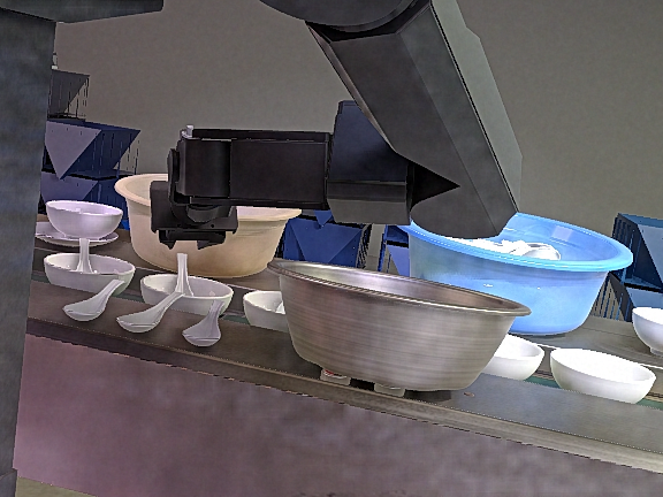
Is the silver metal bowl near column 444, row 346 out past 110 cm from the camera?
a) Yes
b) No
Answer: b
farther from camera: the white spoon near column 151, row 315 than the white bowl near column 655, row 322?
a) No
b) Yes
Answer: a
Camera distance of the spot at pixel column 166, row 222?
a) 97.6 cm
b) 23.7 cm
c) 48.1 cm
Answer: a
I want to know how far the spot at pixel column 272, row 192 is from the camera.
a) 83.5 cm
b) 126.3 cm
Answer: a
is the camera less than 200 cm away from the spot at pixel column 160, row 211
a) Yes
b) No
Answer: a
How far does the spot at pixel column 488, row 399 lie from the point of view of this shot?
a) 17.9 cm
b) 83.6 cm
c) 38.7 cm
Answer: b
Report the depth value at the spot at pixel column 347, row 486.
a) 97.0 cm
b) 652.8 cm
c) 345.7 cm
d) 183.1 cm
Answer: a
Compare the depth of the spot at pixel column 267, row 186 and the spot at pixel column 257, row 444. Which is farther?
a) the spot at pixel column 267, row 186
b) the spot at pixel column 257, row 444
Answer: b
